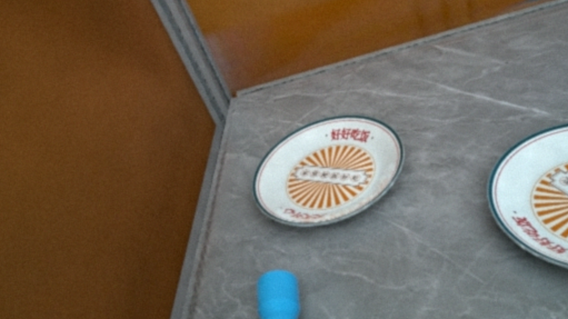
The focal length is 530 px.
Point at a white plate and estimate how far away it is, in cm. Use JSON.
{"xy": [344, 176], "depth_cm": 59.5}
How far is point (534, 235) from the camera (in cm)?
44.8
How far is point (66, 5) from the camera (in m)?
0.54
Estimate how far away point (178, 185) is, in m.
0.68
